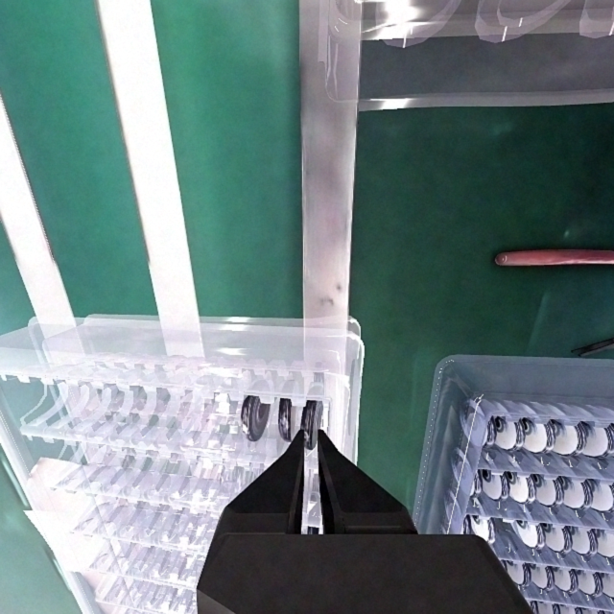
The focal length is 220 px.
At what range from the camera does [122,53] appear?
0.162 meters

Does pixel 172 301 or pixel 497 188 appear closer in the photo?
pixel 497 188

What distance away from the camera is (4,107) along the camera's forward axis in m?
0.183

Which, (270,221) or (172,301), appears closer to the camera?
(270,221)

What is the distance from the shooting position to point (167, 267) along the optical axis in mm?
206

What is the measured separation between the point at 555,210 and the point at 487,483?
23.2 centimetres

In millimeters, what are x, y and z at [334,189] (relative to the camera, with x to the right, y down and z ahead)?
(21, -90, 171)

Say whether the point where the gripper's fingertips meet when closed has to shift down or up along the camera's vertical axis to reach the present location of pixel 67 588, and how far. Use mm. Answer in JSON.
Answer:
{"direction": "down", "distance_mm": 438}

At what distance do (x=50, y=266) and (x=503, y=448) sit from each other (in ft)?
1.454

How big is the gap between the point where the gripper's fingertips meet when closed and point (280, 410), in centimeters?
2.5

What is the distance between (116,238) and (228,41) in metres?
0.178

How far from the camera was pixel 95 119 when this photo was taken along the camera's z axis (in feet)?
0.585

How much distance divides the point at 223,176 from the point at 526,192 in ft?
0.738

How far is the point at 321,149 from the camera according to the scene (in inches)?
6.48

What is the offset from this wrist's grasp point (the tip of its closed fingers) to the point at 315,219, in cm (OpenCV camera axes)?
(0.4, -15.0, 4.4)

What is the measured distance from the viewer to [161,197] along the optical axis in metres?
0.188

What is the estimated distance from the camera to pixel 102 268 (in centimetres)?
21.5

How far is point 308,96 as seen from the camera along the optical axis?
0.514ft

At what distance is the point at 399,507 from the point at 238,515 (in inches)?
1.76

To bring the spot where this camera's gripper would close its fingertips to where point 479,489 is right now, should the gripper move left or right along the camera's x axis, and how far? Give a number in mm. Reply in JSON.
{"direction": "right", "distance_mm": 142}

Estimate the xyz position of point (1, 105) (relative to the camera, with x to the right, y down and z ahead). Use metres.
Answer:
(-0.249, -0.164, 0.182)

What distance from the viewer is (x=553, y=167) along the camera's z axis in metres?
0.153

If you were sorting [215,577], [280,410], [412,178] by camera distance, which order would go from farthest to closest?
[412,178], [280,410], [215,577]

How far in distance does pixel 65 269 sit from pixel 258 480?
0.281 m

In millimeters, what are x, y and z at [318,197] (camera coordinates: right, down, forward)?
(9, -85, 174)

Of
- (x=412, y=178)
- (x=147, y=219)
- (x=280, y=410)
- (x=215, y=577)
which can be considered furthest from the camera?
(x=147, y=219)
